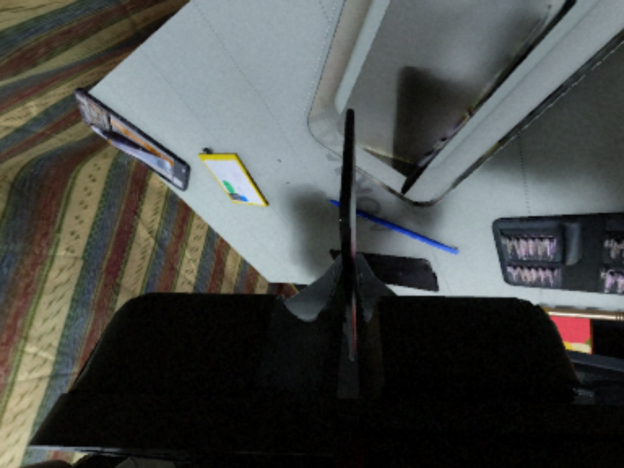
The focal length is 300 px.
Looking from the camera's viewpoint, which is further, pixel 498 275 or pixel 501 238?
pixel 498 275

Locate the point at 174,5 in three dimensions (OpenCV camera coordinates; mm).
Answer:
(-130, -223, 317)

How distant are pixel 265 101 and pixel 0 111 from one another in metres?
0.31

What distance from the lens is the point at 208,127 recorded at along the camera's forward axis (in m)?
0.34

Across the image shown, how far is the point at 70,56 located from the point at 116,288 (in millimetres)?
458

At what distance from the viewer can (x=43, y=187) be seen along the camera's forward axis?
1.911 feet

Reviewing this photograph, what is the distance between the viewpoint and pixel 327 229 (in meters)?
0.39

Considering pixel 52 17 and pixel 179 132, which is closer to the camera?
pixel 52 17

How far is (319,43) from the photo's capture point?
0.21 m

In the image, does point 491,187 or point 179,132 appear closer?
point 491,187

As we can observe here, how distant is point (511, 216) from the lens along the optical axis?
0.23m

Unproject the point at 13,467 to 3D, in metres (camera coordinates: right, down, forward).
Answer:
(-0.460, 0.367, 0.548)

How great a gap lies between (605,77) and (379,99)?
0.12 metres

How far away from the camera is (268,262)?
566 millimetres

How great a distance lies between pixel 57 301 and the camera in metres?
0.58

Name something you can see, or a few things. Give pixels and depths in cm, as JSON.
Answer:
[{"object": "open phone chassis", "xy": [90, 114], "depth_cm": 43.5}]

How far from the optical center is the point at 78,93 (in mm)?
406

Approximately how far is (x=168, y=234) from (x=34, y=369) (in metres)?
0.30
